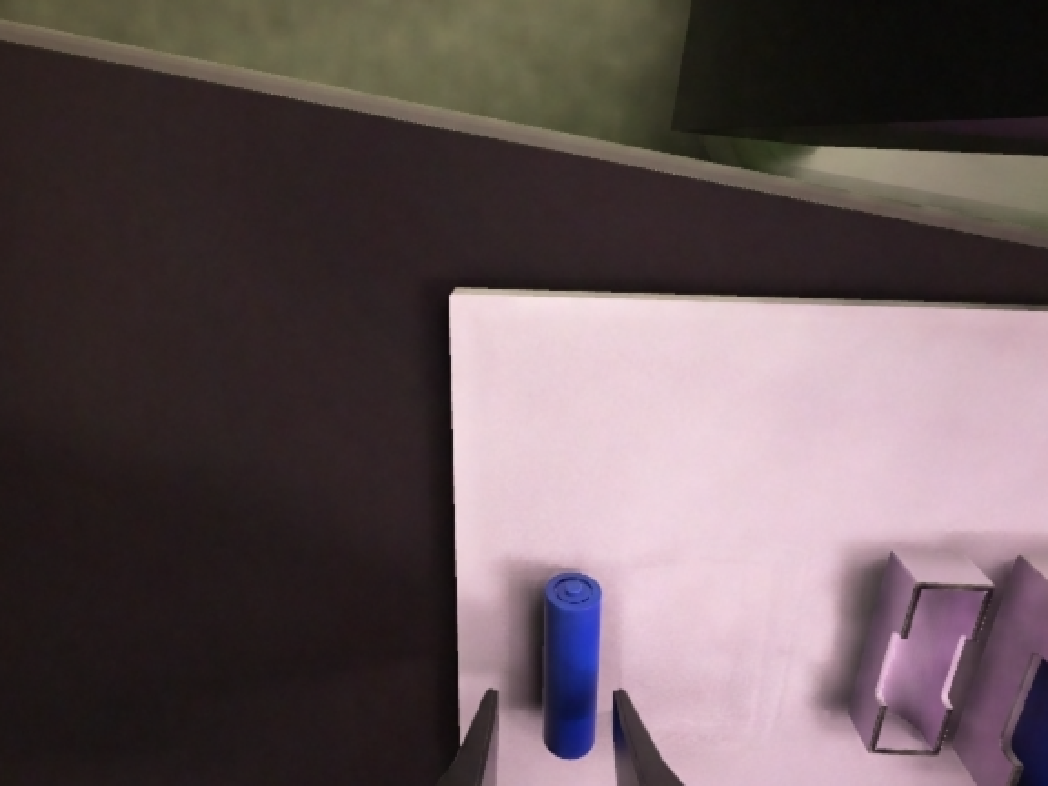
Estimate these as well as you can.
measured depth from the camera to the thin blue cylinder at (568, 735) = 17.2 cm
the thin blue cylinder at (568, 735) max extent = 5.1 cm
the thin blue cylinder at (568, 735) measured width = 1.4 cm
